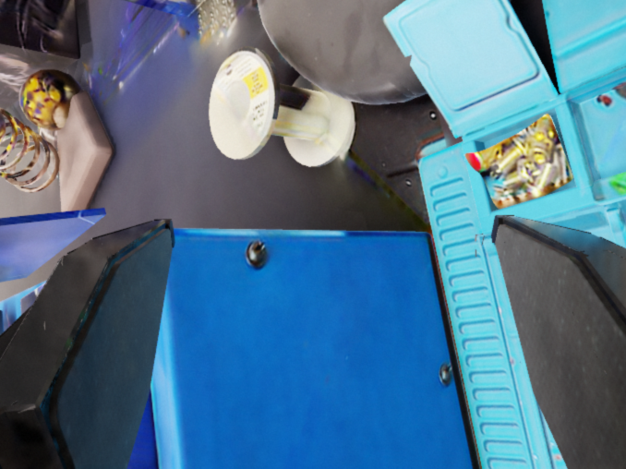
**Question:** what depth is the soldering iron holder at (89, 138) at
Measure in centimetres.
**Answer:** 50.2 centimetres from the camera.

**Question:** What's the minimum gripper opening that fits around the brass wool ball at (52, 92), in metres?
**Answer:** Best guess: 0.047 metres.

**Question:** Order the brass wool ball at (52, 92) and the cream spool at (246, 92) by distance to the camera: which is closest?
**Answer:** That's the cream spool.

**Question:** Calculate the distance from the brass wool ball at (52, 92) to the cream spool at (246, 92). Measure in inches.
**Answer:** Around 12.9 inches, point to point.

